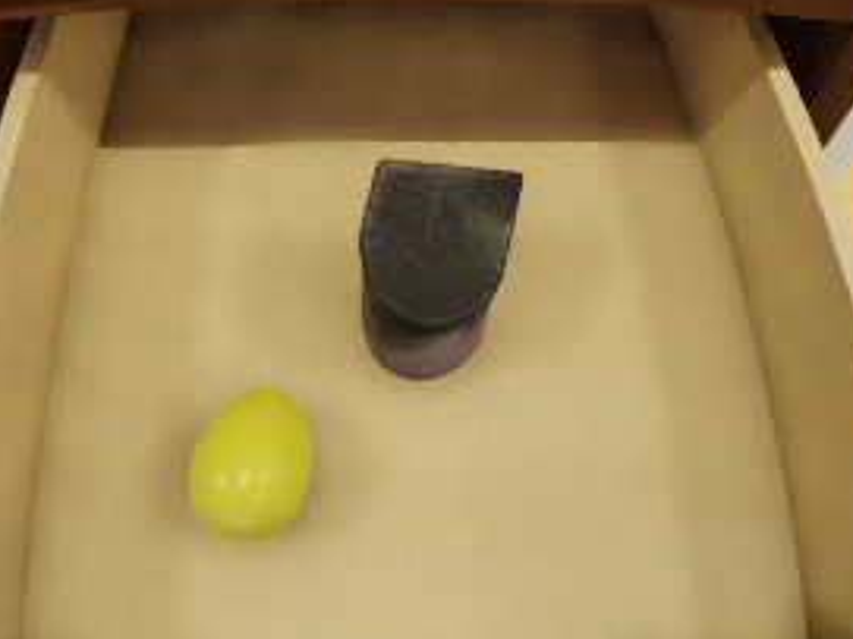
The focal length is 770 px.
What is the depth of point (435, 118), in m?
0.347
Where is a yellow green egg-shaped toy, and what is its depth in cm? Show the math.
Position in the image: (237, 461)
Opposite edges: (188, 464), (311, 464)
Apparent size = 311 - 188 = 123 px
Real size ≈ 3.9 cm
Distance from the camera = focal length × real size / apparent size = 770 × 3.9 / 123 = 24.4 cm
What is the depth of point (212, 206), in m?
0.323
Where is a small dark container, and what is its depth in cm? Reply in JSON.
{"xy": [420, 303], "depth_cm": 23.8}
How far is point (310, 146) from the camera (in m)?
0.339
